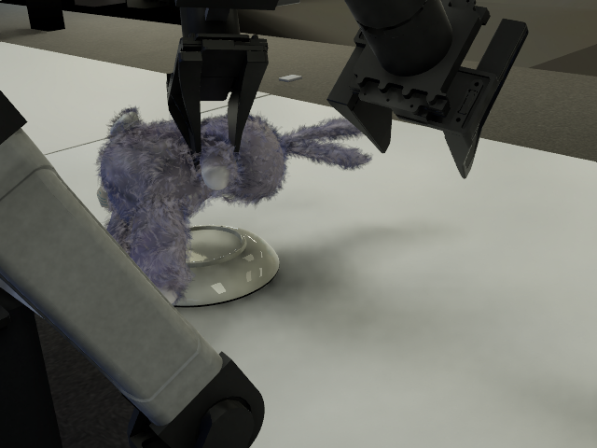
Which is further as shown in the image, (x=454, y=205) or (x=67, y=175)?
(x=67, y=175)

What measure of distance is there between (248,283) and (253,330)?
79 millimetres

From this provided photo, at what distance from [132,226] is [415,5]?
367 millimetres

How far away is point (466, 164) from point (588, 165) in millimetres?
634

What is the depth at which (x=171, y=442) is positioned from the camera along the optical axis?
44.6 centimetres

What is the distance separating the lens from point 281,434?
589mm

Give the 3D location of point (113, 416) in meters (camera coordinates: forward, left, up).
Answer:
(1.818, 0.455, -0.473)

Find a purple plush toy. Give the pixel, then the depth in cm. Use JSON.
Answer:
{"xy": [135, 173], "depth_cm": 72.1}

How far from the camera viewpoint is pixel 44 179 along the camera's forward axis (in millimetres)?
356

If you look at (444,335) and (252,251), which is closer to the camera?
(444,335)

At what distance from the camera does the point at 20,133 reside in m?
0.34

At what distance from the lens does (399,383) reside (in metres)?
0.65

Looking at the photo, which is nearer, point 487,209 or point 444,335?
point 444,335

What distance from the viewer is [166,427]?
0.44 m

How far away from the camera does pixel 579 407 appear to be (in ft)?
1.98

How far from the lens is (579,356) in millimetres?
670

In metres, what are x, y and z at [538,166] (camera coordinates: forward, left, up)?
(1.136, -0.369, 0.088)

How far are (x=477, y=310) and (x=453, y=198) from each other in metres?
0.31
